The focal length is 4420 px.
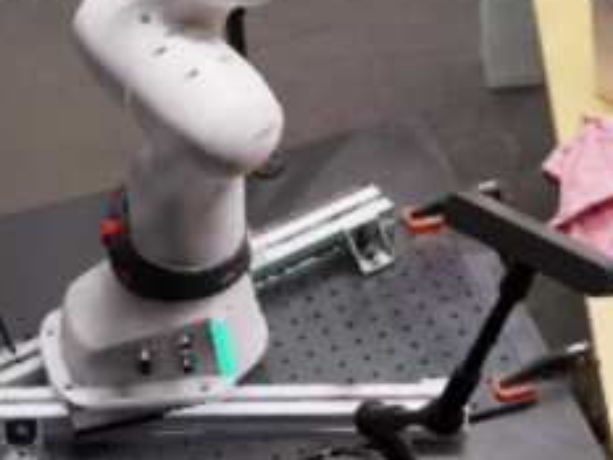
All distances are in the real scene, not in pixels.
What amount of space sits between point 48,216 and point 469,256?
44.1cm

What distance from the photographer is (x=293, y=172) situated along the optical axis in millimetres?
4609

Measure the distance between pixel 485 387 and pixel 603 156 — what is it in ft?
0.990

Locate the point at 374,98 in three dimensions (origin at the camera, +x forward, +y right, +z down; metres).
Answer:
(5.850, 0.091, -0.174)

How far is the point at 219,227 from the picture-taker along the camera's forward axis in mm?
4189

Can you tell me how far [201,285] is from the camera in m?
4.218

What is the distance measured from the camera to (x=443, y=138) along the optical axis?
5786 millimetres

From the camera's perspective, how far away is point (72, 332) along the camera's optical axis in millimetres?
4277

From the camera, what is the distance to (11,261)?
452.7cm

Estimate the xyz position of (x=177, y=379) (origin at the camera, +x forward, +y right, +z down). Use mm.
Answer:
(4287, -125, 145)

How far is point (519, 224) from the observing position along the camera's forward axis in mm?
3684

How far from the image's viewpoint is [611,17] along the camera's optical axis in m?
4.570

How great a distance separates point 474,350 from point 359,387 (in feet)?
1.665

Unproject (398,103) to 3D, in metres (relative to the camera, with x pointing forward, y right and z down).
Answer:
(5.840, 0.122, -0.167)

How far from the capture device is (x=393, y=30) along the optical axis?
19.539 feet

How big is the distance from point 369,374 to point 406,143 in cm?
36.4
